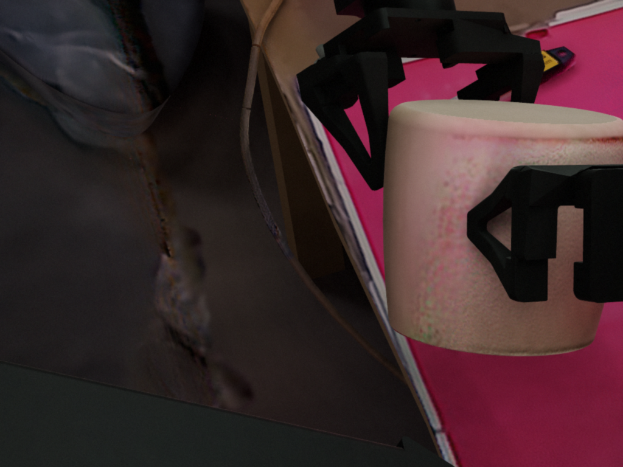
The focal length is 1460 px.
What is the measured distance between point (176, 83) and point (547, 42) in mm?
971

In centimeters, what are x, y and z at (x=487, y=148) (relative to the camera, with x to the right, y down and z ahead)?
(9.4, -4.5, 78.4)

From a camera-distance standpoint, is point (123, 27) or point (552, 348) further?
point (123, 27)

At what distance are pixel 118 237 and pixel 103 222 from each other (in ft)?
0.13

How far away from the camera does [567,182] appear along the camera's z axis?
71.6cm

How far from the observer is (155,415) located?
31.9cm

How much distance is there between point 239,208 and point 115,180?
199mm

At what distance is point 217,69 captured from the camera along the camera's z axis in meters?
2.27

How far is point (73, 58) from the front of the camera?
2098 mm

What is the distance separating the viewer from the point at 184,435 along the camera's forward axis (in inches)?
12.51

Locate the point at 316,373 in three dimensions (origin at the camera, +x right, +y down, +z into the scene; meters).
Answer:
(0.006, 0.175, 1.826)

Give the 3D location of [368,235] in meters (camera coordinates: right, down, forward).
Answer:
(0.041, 0.002, 1.061)

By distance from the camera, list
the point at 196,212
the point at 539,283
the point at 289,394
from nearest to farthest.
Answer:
1. the point at 539,283
2. the point at 289,394
3. the point at 196,212

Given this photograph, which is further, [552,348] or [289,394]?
[289,394]

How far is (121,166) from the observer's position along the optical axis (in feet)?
7.01

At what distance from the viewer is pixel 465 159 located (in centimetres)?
78.8

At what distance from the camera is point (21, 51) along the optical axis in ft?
7.05

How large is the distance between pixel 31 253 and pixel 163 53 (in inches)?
13.52

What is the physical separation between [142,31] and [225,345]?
1.720 ft

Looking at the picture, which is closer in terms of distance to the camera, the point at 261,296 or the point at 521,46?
the point at 521,46

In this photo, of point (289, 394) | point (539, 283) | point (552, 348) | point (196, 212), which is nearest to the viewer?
point (539, 283)

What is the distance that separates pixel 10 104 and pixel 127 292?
0.47 m

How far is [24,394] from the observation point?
1.003 feet
